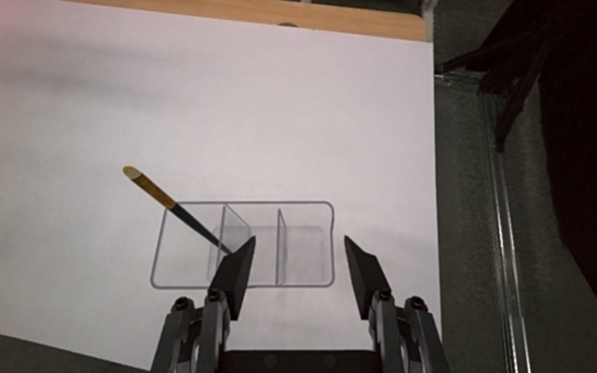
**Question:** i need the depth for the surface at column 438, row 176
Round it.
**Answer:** 103 centimetres

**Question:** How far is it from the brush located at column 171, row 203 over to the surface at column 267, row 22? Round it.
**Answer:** 41 centimetres

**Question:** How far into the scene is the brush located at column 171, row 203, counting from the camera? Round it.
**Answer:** 17 centimetres

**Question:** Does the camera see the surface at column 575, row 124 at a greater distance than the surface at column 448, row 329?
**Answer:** yes

